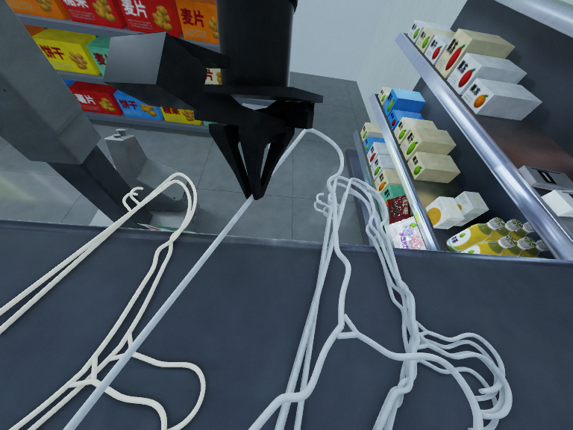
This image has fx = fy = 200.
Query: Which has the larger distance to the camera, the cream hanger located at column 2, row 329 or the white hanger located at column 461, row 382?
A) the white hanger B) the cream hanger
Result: B
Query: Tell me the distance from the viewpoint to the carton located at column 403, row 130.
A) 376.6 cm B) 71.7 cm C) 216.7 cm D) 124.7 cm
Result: D
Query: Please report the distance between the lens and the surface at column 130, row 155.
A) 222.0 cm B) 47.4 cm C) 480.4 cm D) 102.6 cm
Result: D
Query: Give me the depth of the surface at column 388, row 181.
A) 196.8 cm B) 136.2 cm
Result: B
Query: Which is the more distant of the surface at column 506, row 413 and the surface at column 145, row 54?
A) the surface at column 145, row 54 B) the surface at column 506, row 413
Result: B
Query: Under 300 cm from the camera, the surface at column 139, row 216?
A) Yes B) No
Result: A
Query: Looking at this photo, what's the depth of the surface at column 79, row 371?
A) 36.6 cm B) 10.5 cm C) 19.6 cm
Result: C
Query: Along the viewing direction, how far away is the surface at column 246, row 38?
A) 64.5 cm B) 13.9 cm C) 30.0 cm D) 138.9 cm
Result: B
